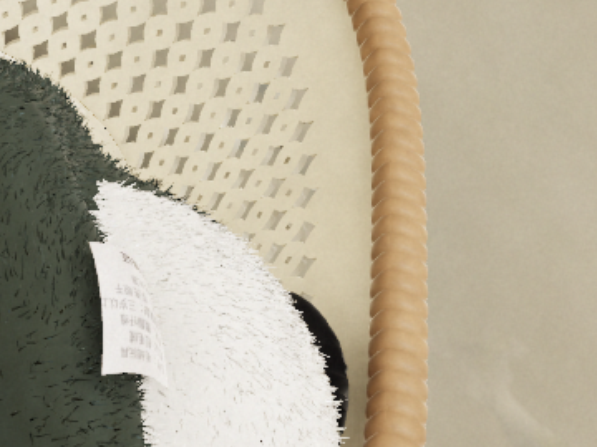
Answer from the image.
Is the spot at <231, 416> more distant from the camera than 0.5 m?
[1] No
[2] Yes
1
From the camera's point of view, how much farther is the spot at <350, 24> than the spot at <155, 348>?
[1] 0.017 m
[2] 0.034 m
[3] 0.142 m
[4] 0.070 m
3
dist the spot at <252, 317> to the spot at <231, 416>?
[1] 0.026 m
[2] 0.045 m
1
Quick one: depth of the spot at <450, 414>?
[1] 0.488 m
[2] 0.269 m
1
Of the spot at <72, 9> and the spot at <425, 270>, which has the smaller depth?
[1] the spot at <425, 270>
[2] the spot at <72, 9>
1
